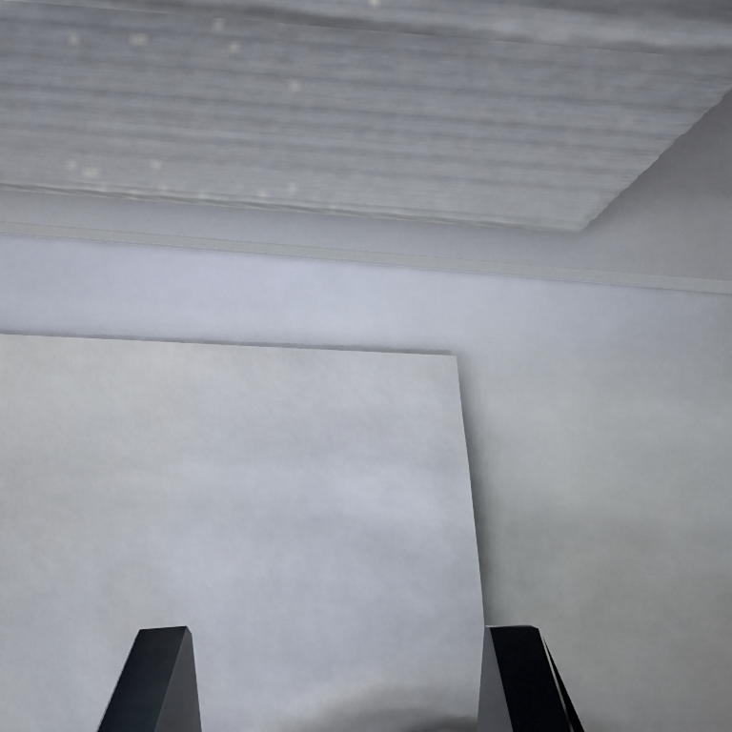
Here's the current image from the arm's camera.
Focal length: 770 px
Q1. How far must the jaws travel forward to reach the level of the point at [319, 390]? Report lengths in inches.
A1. 3 in

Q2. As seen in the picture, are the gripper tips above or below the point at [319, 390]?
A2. Below

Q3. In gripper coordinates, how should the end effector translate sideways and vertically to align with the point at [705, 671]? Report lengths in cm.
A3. 8 cm to the right / 5 cm down

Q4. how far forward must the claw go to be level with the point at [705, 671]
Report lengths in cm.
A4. 5 cm

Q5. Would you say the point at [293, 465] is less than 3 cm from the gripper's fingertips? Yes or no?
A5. No

